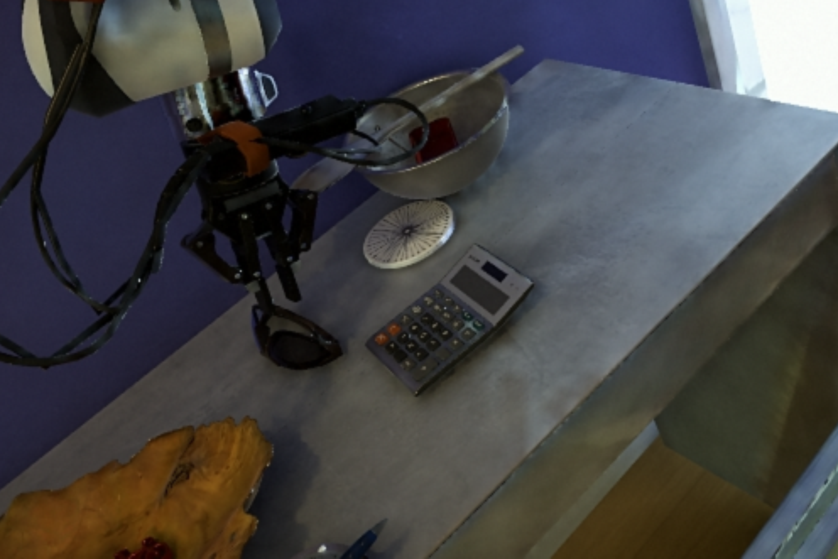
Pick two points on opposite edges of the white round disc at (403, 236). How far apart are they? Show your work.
True span ≈ 10.3 cm
Edges: (365, 256), (452, 212)
Span in the image = √((452 - 365)² + (256 - 212)²) = 97 px
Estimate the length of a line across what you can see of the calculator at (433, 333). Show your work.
True span ≈ 14.5 cm
Edges: (390, 372), (511, 265)
Span in the image = √((511 - 390)² + (372 - 265)²) = 162 px
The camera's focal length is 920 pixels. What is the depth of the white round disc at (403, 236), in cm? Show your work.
Depth = focal length × true span / span in the image = 920 × 10.3 / 97 = 97.7 cm
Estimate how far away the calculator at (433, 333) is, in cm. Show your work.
Depth = focal length × true span / span in the image = 920 × 14.5 / 162 = 82.3 cm
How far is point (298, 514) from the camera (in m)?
0.732
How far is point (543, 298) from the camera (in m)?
0.823
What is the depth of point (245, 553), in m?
0.721
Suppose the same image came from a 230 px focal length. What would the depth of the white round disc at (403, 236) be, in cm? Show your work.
Depth = focal length × true span / span in the image = 230 × 10.3 / 97 = 24.4 cm
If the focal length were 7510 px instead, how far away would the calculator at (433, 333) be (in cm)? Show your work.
Depth = focal length × true span / span in the image = 7510 × 14.5 / 162 = 672.2 cm
